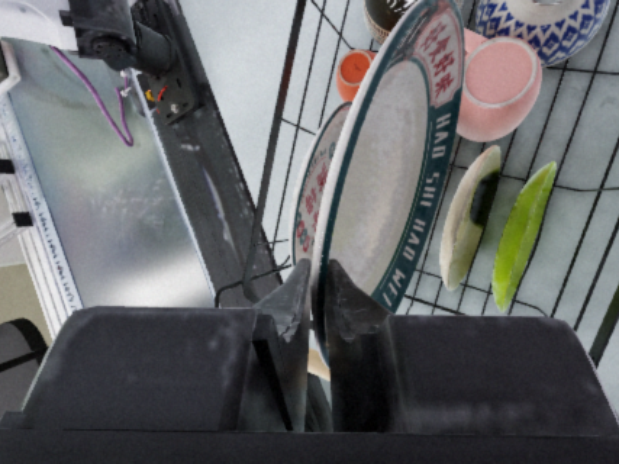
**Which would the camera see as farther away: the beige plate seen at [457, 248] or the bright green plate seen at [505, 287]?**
the beige plate

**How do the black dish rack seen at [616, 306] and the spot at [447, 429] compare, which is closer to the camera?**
the spot at [447, 429]

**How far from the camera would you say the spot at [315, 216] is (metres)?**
about 0.380 metres

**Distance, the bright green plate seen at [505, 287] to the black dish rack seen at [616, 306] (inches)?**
about 2.8 inches

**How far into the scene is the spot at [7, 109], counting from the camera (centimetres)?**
about 72.2 centimetres

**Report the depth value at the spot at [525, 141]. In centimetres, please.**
about 38.2 centimetres

